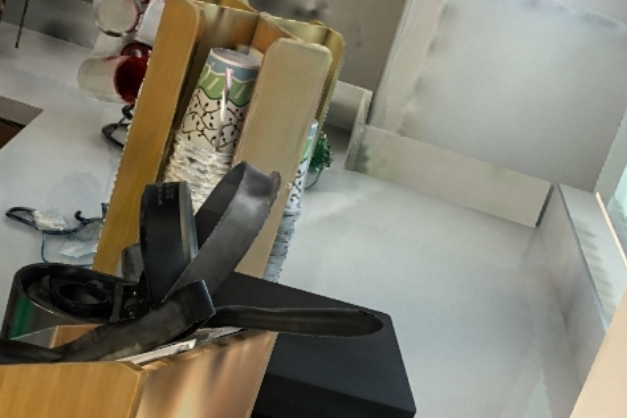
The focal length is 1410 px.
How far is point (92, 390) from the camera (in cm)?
87.2
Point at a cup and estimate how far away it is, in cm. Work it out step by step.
Position in the image: (199, 110)
Edges: (202, 149), (234, 51)
Size in the image = sqrt((234 - 202)^2 + (149 - 51)^2) = 103 px
Actual size ≈ 13.1 cm
Depth = focal length * actual size / size in the image = 1410 * 13.1 / 103 = 179.3 cm
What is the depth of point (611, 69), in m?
2.875
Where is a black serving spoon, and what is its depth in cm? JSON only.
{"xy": [243, 319], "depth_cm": 94.8}
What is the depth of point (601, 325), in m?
2.199
